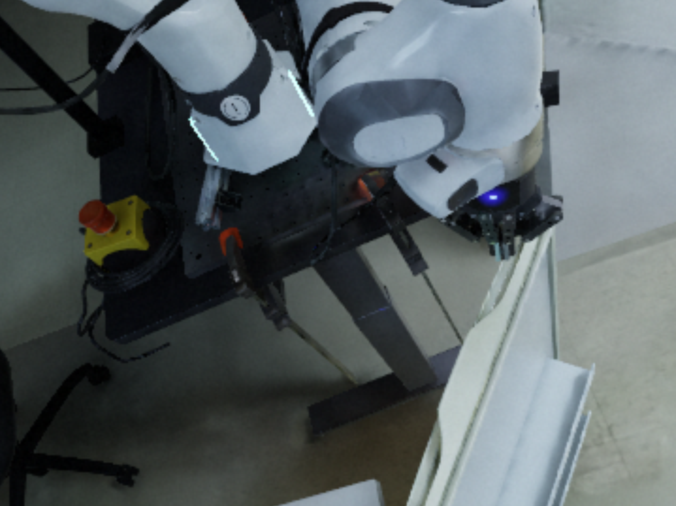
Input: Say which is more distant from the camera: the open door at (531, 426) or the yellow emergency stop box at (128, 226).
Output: the open door
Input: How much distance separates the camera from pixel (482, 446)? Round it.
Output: 75 cm
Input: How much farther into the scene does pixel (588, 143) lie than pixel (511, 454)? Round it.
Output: 21 cm
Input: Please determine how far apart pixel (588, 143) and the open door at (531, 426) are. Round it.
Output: 57 cm
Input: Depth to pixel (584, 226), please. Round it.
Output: 146 cm
